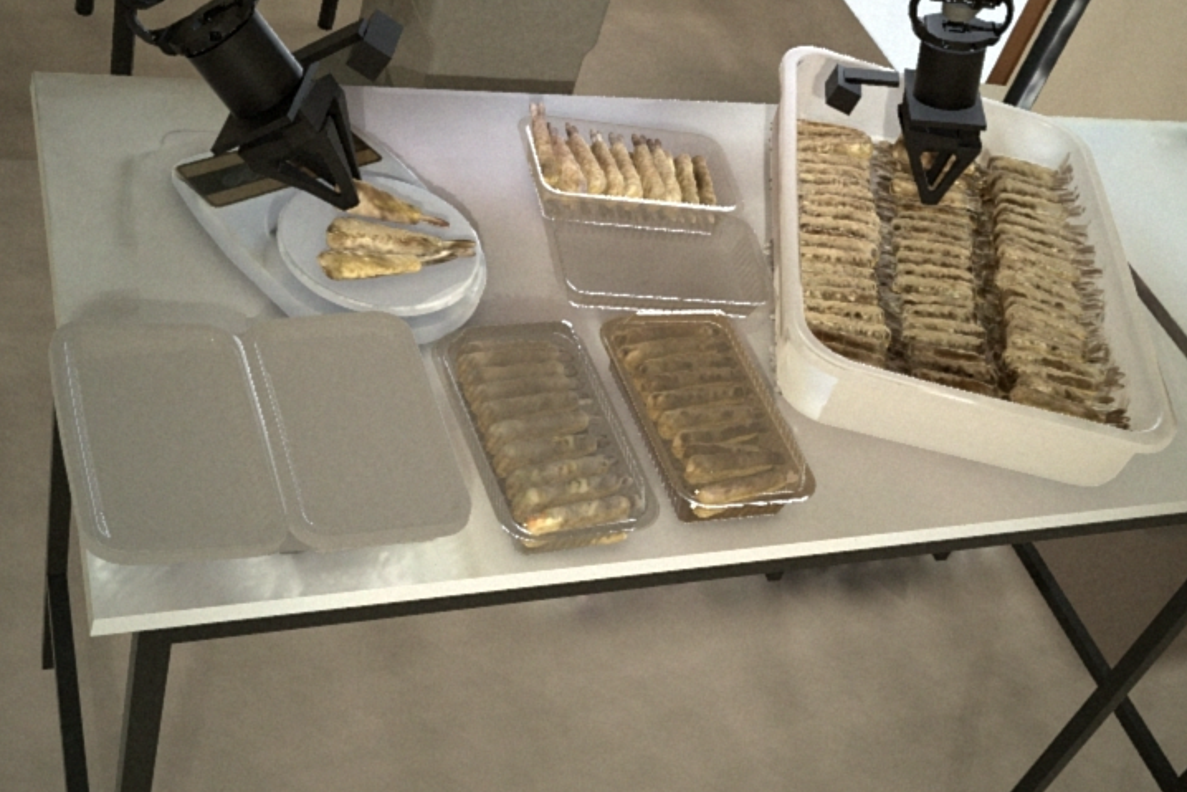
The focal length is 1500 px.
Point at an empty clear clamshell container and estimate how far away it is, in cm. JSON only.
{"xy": [346, 462], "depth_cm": 93.4}
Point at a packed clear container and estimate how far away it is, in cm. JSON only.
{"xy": [710, 371], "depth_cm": 106.1}
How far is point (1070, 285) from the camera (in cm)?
130.9
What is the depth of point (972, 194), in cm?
141.2
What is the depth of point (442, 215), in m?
1.132
